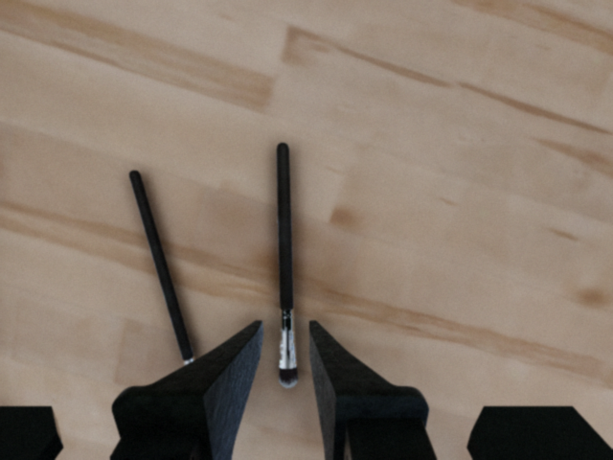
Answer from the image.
**Which is the more distant of point (438, 402) and point (91, 15)? Use a full sentence.**
Between point (438, 402) and point (91, 15), the more distant from the lens is point (438, 402).

**distance from camera to the thin makeup brush at (158, 260)? Use mm. Use a full sentence.**
The thin makeup brush at (158, 260) appears at a camera distance of 160 mm.

**What's the camera's distance to point (57, 135)? Use mm. Use a full sentence.**
The camera sees point (57, 135) at a depth of 157 mm.

**Let me know how far beyond point (423, 7) point (56, 370) sits along the viewing direction. Use mm. Use a full sentence.**
The depth of point (56, 370) exceeds that of point (423, 7) by 35 mm.

**Can you tell how far point (144, 181) is from the camera? Use mm. Use a full sentence.**
From the lens, point (144, 181) is about 160 mm away.

**how far away is point (299, 455) from the camera in this shot
Use mm. Use a full sentence.**
Seen from the camera, point (299, 455) lies at a depth of 187 mm.

**Estimate the true distance between the thin makeup brush at (158, 260) and point (57, 135). Use mm. Use a full sentence.**
The vector from the thin makeup brush at (158, 260) to point (57, 135) has a length of 84 mm.

